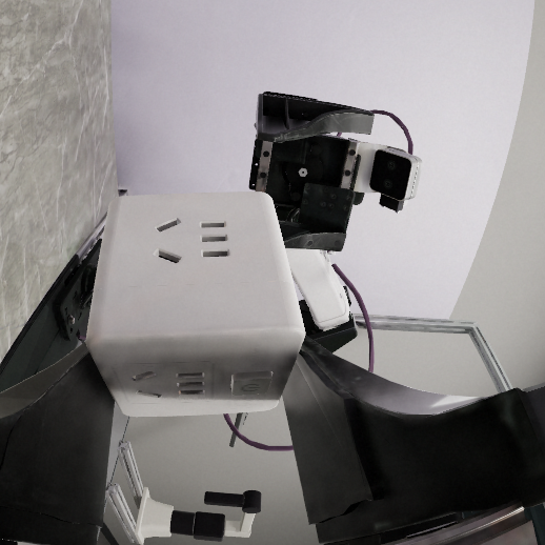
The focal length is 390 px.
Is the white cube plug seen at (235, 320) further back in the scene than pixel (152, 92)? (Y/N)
N.
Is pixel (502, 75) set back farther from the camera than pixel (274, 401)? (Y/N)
Y.
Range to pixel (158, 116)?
~719 mm.
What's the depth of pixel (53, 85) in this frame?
~405 mm.
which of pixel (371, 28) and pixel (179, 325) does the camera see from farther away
Pixel (371, 28).
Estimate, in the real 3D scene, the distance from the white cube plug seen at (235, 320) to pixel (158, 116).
~735 mm.
